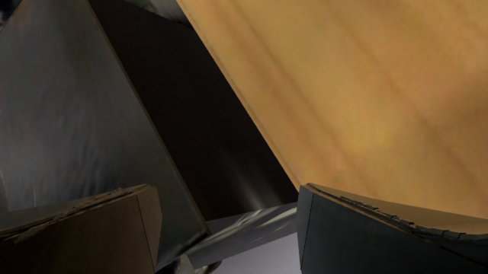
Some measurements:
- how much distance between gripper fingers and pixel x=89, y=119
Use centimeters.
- approx 20.3 centimeters
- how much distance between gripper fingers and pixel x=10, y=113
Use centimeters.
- approx 27.6 centimeters
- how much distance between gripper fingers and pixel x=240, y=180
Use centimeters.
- approx 21.7 centimeters
